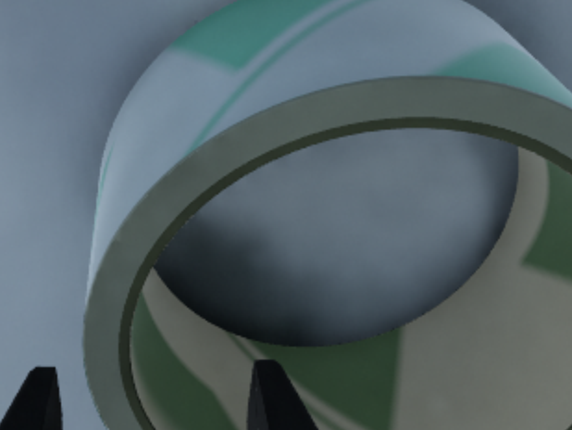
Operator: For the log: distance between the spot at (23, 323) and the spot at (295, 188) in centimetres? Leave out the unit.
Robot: 6.7
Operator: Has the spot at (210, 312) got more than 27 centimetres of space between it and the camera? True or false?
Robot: False.
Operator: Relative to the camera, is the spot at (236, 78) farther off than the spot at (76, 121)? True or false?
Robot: False.
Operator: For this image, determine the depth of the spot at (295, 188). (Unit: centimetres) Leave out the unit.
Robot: 17.0
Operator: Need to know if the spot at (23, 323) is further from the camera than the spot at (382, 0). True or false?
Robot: True.
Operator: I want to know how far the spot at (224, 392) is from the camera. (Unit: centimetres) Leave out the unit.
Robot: 16.8
